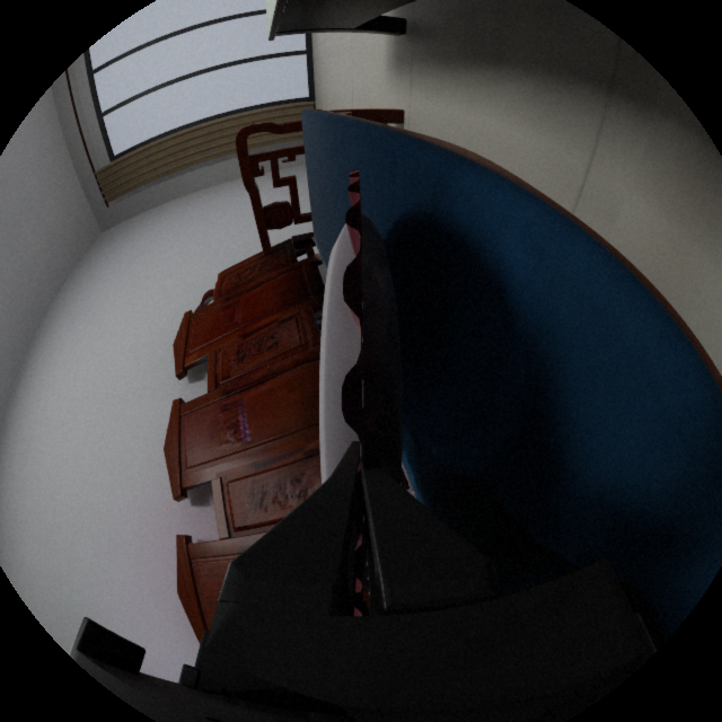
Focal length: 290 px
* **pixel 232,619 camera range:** 1.0 inches
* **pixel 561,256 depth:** 4.6 inches
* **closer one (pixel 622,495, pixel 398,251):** pixel 622,495
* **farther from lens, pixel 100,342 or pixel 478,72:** pixel 100,342
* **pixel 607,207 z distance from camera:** 12.7 inches
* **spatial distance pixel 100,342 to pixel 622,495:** 73.0 inches
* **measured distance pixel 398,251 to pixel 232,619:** 13.8 inches
